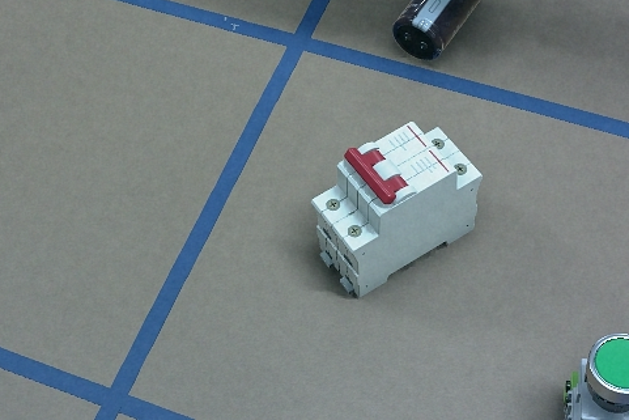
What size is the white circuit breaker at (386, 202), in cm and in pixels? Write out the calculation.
True size: about 8.4 cm
Edge pixels: (320, 243), (465, 156)
Apparent size = sqrt((465 - 320)^2 + (243 - 156)^2) = 169 px
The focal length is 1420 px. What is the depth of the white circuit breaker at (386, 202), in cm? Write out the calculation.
Distance from the camera = focal length * true size / apparent size = 1420 * 8.4 / 169 = 70.6 cm
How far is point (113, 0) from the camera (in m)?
0.846
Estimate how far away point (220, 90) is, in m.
0.798
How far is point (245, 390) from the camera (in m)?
0.691
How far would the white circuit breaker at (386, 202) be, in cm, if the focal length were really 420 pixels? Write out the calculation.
Distance from the camera = focal length * true size / apparent size = 420 * 8.4 / 169 = 20.9 cm
